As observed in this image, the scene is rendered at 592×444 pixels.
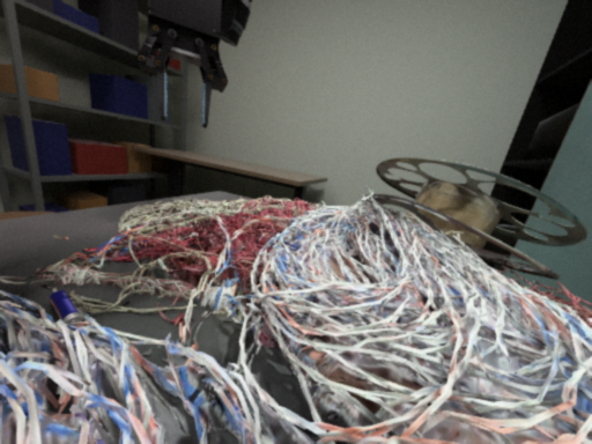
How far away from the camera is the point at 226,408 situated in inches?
5.13

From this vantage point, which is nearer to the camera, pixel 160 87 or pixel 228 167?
pixel 160 87

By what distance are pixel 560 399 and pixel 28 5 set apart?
2074mm

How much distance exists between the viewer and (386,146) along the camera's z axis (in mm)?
1743

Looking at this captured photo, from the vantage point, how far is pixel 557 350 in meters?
0.12

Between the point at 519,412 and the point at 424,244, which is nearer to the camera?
the point at 519,412

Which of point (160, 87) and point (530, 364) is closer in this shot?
point (530, 364)

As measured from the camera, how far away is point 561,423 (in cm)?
10.8

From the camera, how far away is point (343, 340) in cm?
14.5

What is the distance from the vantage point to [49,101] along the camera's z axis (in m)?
1.27

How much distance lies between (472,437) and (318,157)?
77.26 inches

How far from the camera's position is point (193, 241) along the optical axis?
1.037ft

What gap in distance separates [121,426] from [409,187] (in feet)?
6.28

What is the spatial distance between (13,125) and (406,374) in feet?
7.12

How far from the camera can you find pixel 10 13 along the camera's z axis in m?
1.08

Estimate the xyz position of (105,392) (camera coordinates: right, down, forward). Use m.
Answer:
(-0.099, 0.089, 0.122)

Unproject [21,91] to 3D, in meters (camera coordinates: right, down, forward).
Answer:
(-1.365, -0.646, 1.164)
